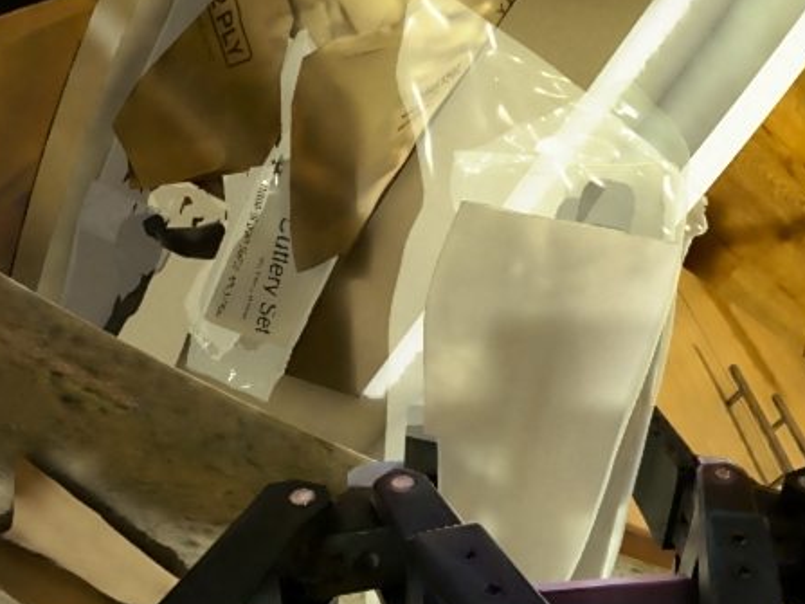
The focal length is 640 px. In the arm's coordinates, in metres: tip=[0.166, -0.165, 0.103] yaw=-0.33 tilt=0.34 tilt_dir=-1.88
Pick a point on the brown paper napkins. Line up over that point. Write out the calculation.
Brown paper napkins: at (67, 583)
Where the gripper would land: (482, 192)
Offset right in the image ≈ -0.193 m
Offset up in the image ≈ -0.132 m
Image right, in the arm's axes = (cos(yaw), sin(yaw)) = (cos(-0.33), sin(-0.33)) = (0.946, -0.324)
Image up, in the arm's axes = (-sin(yaw), cos(yaw)) = (0.324, 0.946)
Move = offset right × image right + offset up × image up = -0.193 × (0.946, -0.324) + (-0.132) × (0.324, 0.946) = (-0.225, -0.062) m
Goal = tip + move = (0.166, -0.165) + (-0.225, -0.062) = (-0.059, -0.227) m
Distance to move = √((-0.225)² + (-0.062)²) = 0.233 m
Lined up already (within 0.02 m)? 0.233 ≥ 0.02, so no
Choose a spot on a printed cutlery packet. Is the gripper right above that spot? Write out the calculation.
Printed cutlery packet: at (258, 345)
Where the gripper would land: (482, 192)
Offset right in the image ≈ -0.110 m
Offset up in the image ≈ -0.075 m
Image right, in the arm's axes = (cos(yaw), sin(yaw)) = (cos(-0.33), sin(-0.33)) = (0.946, -0.324)
Image up, in the arm's axes = (-sin(yaw), cos(yaw)) = (0.324, 0.946)
Move = offset right × image right + offset up × image up = -0.110 × (0.946, -0.324) + (-0.075) × (0.324, 0.946) = (-0.128, -0.035) m
Goal = tip + move = (0.166, -0.165) + (-0.128, -0.035) = (0.038, -0.200) m
Distance to move = √((-0.128)² + (-0.035)²) = 0.133 m
Lined up (within 0.02 m)? 0.133 ≥ 0.02, so no
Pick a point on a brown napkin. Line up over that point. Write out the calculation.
Brown napkin: at (231, 94)
Where the gripper would land: (482, 192)
Offset right in the image ≈ -0.110 m
Offset up in the image ≈ 0.052 m
Image right, in the arm's axes = (cos(yaw), sin(yaw)) = (cos(-0.33), sin(-0.33)) = (0.946, -0.324)
Image up, in the arm's axes = (-sin(yaw), cos(yaw)) = (0.324, 0.946)
Move = offset right × image right + offset up × image up = -0.110 × (0.946, -0.324) + 0.052 × (0.324, 0.946) = (-0.087, 0.085) m
Goal = tip + move = (0.166, -0.165) + (-0.087, 0.085) = (0.079, -0.080) m
Distance to move = √((-0.087)² + 0.085²) = 0.122 m
Lined up already (within 0.02 m)? 0.122 ≥ 0.02, so no
